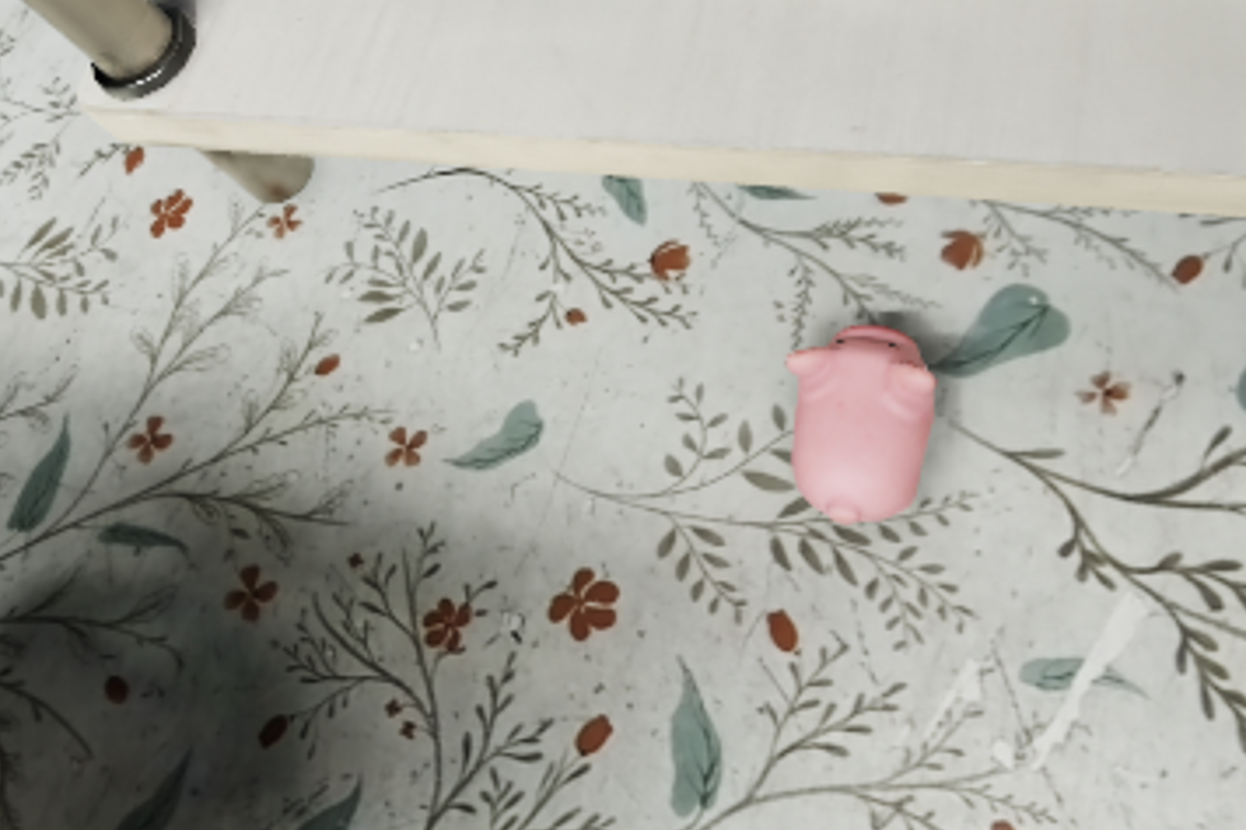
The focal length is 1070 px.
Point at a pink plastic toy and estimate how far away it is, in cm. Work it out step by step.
Location: (880, 393)
Edges: (857, 325), (871, 521)
Apparent size = √((871 - 857)² + (521 - 325)²) = 196 px
Physical size ≈ 4.6 cm
Distance from the camera = focal length · physical size / apparent size = 1070 · 4.6 / 196 = 25.1 cm
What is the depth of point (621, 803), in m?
0.237
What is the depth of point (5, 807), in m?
0.274
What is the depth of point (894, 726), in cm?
22.9
